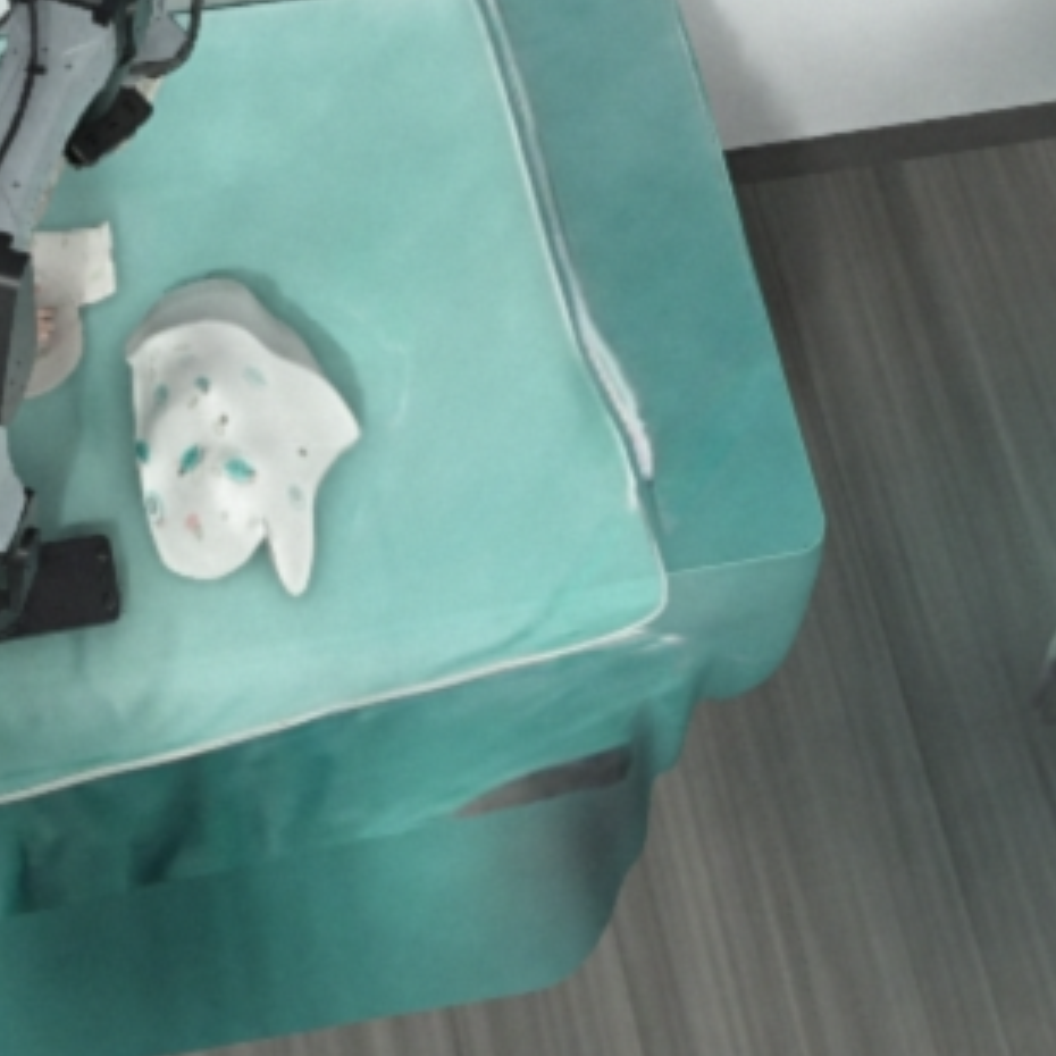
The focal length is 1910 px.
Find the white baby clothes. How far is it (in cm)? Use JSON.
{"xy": [209, 471], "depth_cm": 145.5}
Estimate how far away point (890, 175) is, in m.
2.389
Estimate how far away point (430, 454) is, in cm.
152.7
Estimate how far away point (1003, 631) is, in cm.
216.8
